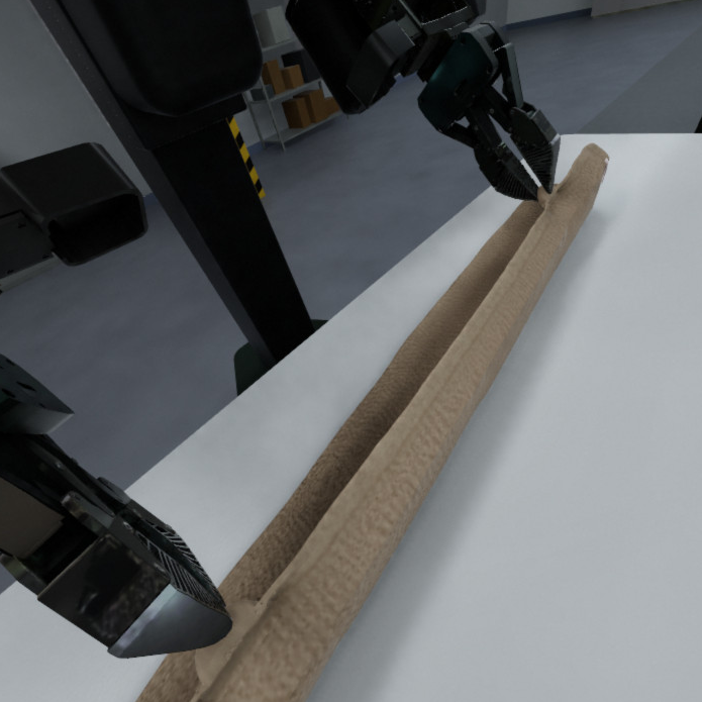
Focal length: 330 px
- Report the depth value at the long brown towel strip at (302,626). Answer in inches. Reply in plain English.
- The depth is 6.5 inches.
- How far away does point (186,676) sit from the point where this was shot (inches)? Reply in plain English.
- Estimated at 7.8 inches.
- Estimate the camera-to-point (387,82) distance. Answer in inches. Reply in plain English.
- Maybe 12.8 inches.
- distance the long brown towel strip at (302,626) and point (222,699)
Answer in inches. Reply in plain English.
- ~1.7 inches
